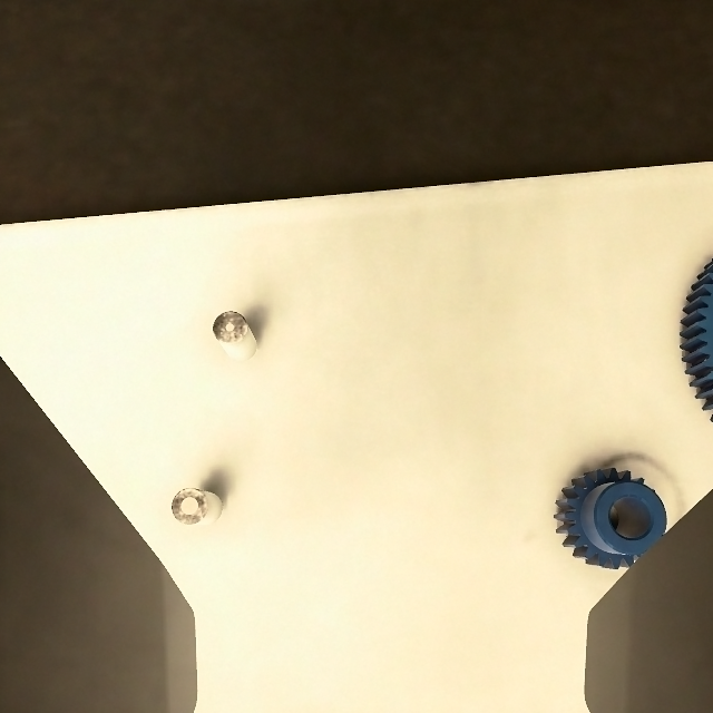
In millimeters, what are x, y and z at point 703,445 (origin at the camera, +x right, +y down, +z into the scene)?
(83, 21, 187)

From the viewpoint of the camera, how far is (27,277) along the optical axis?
0.643 ft

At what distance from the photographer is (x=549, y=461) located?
18.6 centimetres

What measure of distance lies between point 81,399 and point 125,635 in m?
0.131

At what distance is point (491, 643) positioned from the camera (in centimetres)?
17.7

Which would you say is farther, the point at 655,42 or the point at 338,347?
the point at 655,42

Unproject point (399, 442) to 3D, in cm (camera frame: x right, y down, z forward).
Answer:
(1.0, 2.1, 18.7)

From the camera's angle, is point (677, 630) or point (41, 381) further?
point (41, 381)

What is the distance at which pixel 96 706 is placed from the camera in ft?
0.201

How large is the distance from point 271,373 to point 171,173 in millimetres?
63

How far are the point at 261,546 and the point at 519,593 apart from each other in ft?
0.199

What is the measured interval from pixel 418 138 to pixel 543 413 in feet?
0.267

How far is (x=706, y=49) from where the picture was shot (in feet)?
0.715

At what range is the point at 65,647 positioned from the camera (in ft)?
0.182

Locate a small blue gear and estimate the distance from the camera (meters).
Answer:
(584,507), 0.172 meters

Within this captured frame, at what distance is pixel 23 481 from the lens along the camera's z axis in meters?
0.049

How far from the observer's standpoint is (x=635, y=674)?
7.8cm

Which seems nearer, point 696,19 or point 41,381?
point 41,381
